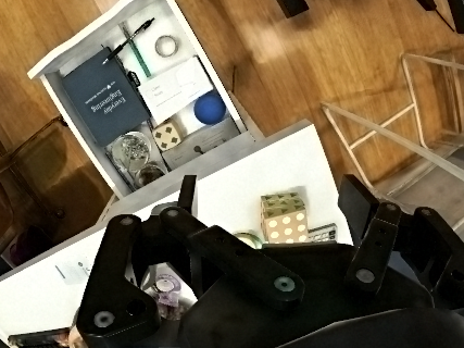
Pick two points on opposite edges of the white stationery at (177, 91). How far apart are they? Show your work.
Actual span: about 8.1 cm
Edges: (166, 71), (185, 106)
Apparent span = sqrt((185 - 166)^2 + (106 - 71)^2) = 40 px
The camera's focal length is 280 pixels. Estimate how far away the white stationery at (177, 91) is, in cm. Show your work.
Distance = focal length * actual span / apparent span = 280 * 8.1 / 40 = 56.7 cm
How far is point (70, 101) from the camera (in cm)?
54.5
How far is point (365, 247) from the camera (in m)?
0.085
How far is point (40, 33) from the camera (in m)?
0.891
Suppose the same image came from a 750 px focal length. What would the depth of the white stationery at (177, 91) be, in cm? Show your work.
Distance = focal length * actual span / apparent span = 750 * 8.1 / 40 = 151.9 cm
